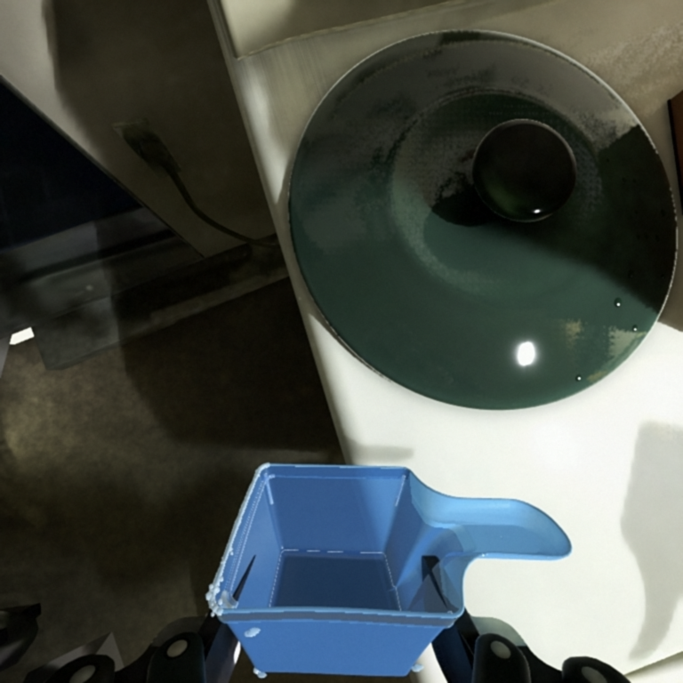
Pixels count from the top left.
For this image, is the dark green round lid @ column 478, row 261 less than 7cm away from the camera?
No
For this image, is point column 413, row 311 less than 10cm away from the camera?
No
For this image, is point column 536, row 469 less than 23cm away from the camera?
Yes
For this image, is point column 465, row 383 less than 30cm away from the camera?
Yes
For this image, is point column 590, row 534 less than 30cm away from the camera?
Yes
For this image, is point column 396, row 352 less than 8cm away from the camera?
No
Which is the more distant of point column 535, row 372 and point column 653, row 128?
point column 653, row 128
